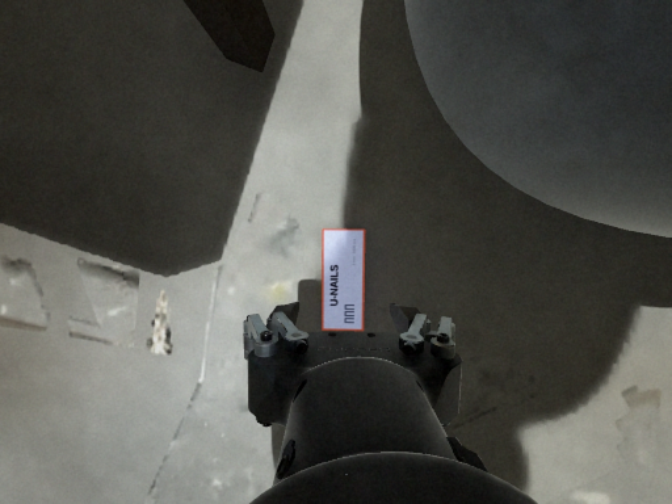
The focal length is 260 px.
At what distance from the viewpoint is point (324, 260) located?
0.265 meters

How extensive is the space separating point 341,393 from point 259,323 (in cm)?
7.4

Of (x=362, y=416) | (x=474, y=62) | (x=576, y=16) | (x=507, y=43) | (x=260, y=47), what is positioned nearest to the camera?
(x=362, y=416)

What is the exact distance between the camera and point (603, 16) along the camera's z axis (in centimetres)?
8.4

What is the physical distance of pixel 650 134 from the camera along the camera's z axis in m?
0.100

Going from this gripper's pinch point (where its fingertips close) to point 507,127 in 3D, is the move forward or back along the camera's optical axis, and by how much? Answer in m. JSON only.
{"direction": "back", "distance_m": 0.078}

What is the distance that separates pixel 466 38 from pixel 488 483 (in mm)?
180

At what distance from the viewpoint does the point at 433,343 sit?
0.114m

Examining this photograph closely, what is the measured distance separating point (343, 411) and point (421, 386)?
0.042 metres

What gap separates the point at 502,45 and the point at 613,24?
1.70 inches

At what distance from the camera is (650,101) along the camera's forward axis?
9.1 centimetres

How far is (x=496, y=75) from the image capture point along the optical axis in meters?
0.132

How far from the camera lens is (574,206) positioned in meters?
0.193

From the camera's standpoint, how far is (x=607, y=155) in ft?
0.396

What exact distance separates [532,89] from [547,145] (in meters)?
0.035

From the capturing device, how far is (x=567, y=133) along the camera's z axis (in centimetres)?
12.5

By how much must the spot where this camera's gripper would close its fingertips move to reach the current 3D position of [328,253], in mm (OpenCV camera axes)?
(-14, -43, 32)

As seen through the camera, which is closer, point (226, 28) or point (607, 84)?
point (607, 84)

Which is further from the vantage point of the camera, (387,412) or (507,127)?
(507,127)

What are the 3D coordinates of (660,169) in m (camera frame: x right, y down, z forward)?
(0.136, -0.034, 0.110)

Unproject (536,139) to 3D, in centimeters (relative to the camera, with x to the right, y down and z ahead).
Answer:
(10.9, -6.1, 14.4)

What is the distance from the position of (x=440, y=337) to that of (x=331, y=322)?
0.168 meters

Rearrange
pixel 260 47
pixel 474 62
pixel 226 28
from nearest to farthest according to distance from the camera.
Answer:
1. pixel 474 62
2. pixel 226 28
3. pixel 260 47

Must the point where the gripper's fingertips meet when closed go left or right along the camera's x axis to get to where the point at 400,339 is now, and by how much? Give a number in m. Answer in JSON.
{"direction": "right", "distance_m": 0.022}

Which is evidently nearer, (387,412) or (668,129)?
(387,412)

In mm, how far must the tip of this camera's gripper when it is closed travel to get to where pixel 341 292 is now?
36

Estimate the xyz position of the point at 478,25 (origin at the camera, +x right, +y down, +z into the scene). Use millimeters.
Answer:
(67, -107, 125)
